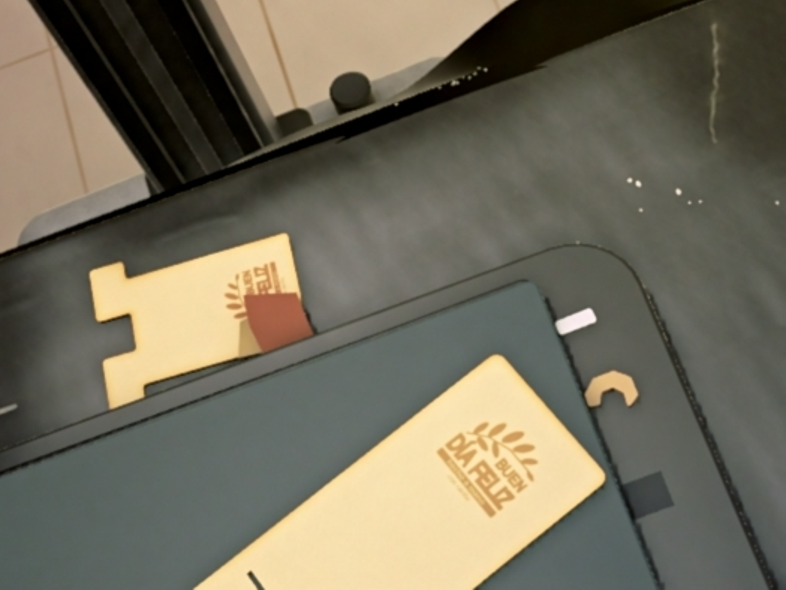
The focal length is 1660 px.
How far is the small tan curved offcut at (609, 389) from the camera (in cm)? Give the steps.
True span ≈ 2.4 cm
Edges: (586, 390), (635, 388)
Span in the image = √((635 − 586)² + (390 − 388)²) = 49 px
Distance = focal length × true span / span in the image = 1660 × 2.4 / 49 = 81.3 cm
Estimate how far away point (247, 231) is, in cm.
90.2
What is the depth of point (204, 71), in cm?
118.3
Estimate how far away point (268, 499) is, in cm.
79.4
